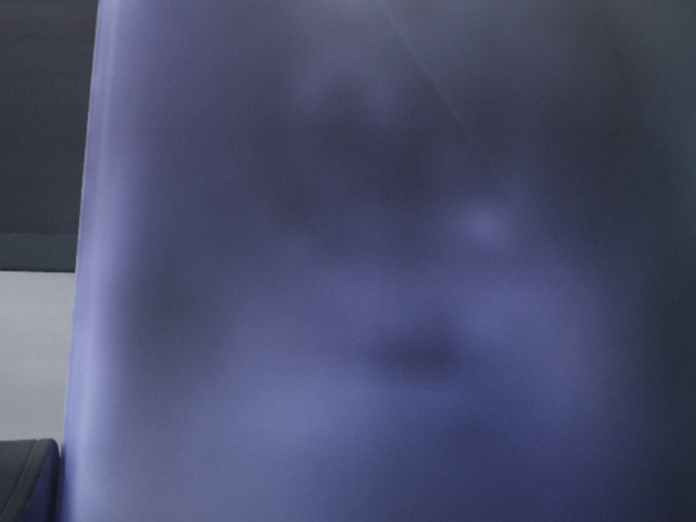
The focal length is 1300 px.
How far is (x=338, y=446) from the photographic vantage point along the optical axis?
13.9 centimetres

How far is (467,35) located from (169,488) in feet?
0.216

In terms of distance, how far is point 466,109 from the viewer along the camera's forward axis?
0.156m

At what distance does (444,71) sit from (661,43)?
27mm

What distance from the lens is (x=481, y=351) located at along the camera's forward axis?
14.4cm

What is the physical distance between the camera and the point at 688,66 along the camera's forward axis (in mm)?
158

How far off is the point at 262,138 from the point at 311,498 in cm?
4.3

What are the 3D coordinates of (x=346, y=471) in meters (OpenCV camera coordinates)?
(0.000, 0.022, 0.138)

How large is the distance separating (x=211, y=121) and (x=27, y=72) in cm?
110.5

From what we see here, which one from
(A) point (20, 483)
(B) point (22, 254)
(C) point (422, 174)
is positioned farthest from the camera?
(B) point (22, 254)

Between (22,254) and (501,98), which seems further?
(22,254)

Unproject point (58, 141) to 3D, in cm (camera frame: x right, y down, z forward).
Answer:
(-26.2, -10.8, 118.5)

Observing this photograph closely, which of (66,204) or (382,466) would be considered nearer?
(382,466)

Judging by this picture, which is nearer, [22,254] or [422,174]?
[422,174]

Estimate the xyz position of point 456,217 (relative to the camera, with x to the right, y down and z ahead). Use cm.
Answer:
(1.3, -0.5, 15.0)

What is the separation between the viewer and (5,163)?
46.45 inches

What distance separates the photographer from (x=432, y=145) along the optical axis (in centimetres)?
15.4

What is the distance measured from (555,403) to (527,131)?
0.111ft

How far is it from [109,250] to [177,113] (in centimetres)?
1.9

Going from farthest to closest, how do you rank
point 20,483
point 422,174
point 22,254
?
point 22,254, point 422,174, point 20,483

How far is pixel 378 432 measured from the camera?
0.460ft

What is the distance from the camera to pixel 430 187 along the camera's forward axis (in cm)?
15.2

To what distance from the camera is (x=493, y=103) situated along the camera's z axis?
156mm
